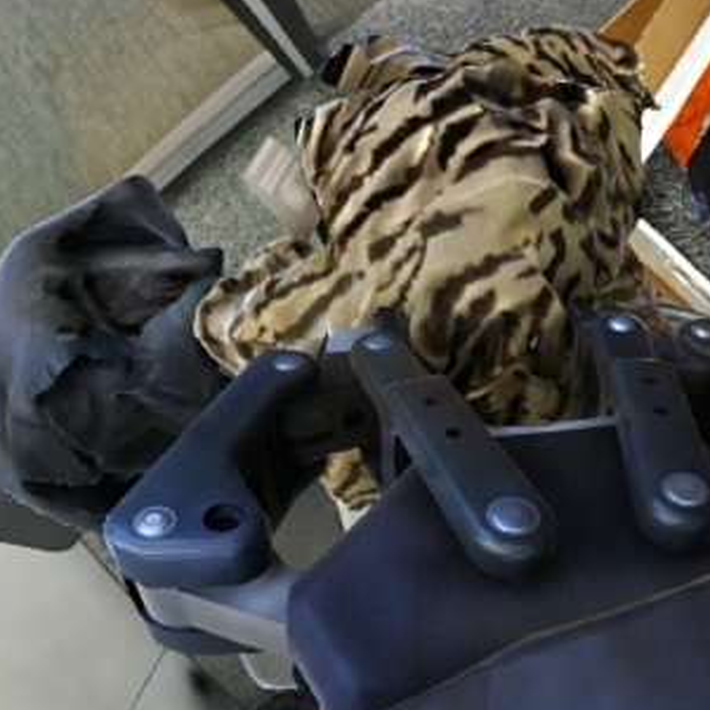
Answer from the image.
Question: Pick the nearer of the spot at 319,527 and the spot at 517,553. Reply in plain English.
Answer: Closer: the spot at 517,553

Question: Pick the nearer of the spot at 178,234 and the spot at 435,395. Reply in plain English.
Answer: Closer: the spot at 435,395

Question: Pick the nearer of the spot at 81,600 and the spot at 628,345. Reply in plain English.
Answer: Closer: the spot at 628,345

